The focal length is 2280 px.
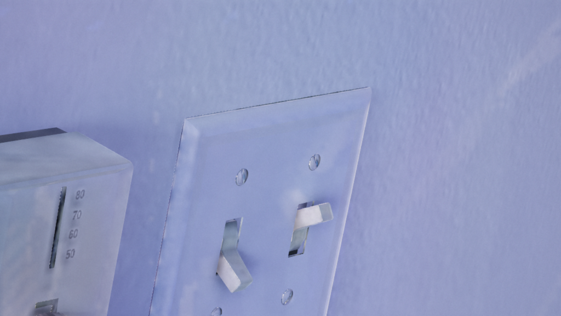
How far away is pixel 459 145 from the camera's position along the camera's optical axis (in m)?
1.026

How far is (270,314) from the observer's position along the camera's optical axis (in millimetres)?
947

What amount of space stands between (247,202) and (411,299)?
0.518 ft

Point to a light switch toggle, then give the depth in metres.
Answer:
(238,275), 0.903 metres

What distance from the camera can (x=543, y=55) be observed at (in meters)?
1.056

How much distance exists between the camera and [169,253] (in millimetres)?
883

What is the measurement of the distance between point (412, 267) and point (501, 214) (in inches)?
2.63

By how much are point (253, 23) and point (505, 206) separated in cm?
24.0

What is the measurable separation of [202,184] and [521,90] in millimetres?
225

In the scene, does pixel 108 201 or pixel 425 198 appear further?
pixel 425 198

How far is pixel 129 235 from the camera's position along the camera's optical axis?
866mm

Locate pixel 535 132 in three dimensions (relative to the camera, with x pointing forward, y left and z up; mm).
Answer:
(1074, -120, 12)

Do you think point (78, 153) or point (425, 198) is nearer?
point (78, 153)

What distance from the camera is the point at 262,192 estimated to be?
91.3 cm

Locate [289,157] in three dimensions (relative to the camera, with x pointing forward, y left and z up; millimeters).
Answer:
(919, -4, 0)

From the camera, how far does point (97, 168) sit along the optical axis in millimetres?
776

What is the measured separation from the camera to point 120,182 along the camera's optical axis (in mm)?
785
